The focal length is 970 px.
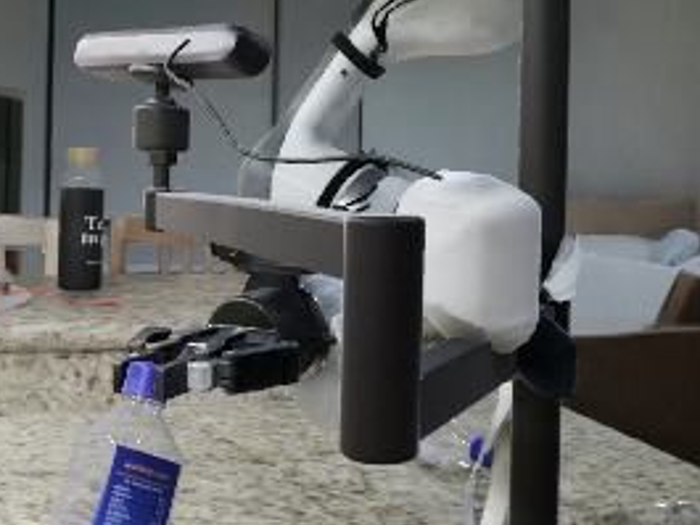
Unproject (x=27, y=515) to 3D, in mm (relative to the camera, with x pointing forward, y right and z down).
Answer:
(918, -305, 237)

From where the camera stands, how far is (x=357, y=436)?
35.6 cm

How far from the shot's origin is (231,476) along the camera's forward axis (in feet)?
3.475

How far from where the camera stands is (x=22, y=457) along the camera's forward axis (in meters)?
1.080

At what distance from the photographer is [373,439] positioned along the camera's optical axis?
0.354 metres

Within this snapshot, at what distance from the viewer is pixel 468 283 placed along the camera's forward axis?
45.3 cm

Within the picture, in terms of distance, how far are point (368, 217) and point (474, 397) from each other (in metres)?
0.124

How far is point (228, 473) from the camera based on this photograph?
106.7 cm

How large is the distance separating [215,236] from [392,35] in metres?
0.384

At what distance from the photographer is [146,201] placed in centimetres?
63.2

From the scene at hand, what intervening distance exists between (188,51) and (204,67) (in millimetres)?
15

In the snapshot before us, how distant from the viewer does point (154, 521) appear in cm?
59.4

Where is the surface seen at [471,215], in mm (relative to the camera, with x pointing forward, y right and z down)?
(453, 55, -23)

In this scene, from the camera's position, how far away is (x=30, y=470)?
1.040 m

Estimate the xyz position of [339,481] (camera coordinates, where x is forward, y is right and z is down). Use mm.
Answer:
(1062, -14, 231)
